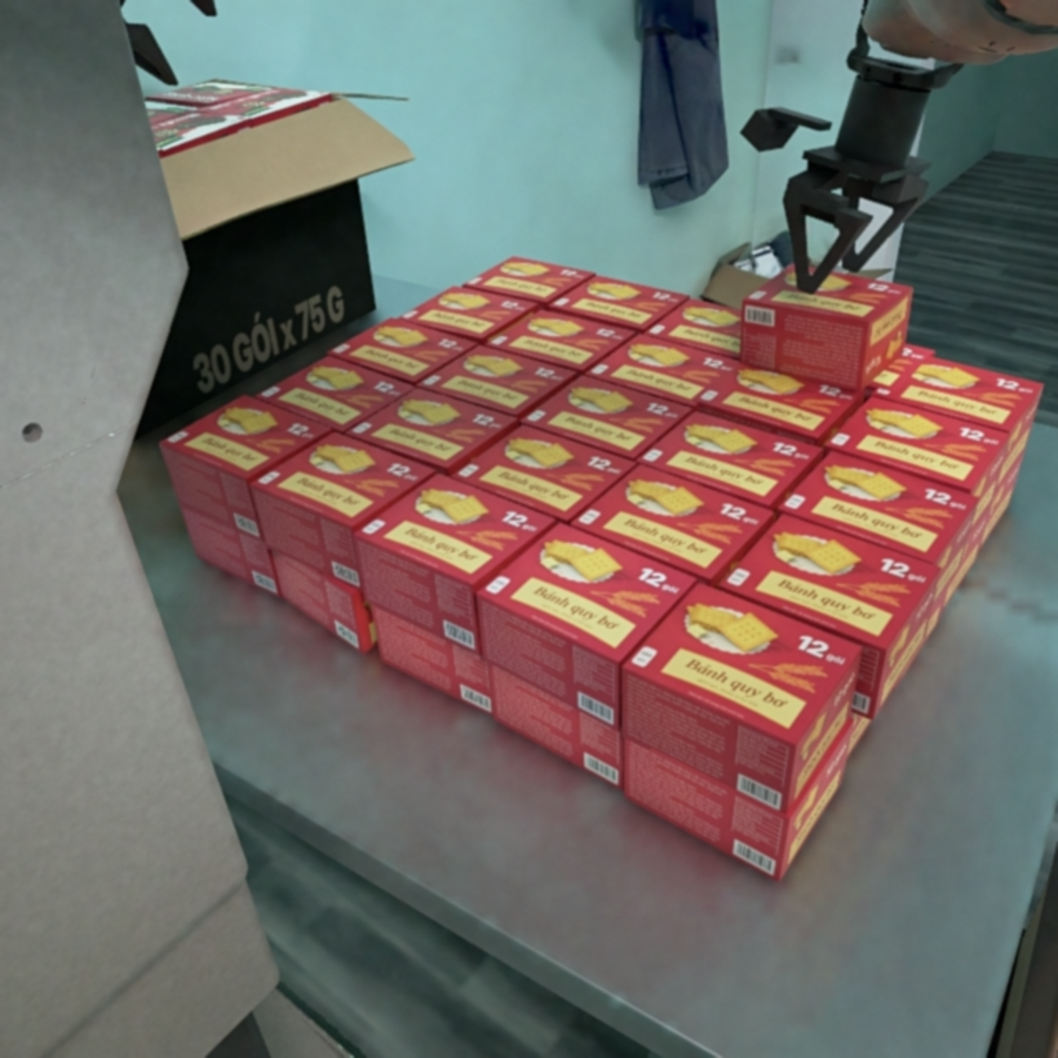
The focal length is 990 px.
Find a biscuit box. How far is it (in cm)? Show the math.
Location: (816, 327)
Edge pixels: (741, 311), (904, 342)
Apparent size = sqrt((904 - 741)**2 + (342 - 311)**2) = 166 px
True size ~ 14.4 cm
Distance from the camera = focal length * true size / apparent size = 990 * 14.4 / 166 = 85.9 cm
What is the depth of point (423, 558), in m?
0.659
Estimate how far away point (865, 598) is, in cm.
61.1
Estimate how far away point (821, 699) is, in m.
0.544
